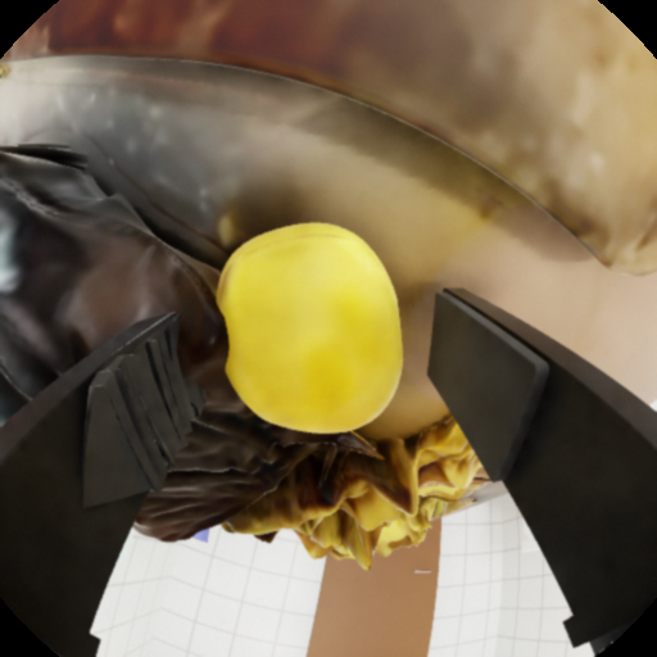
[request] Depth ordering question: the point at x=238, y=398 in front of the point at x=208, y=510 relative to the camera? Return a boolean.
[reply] true
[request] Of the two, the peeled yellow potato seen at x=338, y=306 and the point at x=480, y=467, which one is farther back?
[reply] the point at x=480, y=467
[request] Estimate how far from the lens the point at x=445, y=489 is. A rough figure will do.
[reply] about 8 inches
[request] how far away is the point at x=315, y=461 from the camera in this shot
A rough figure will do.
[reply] about 8 inches
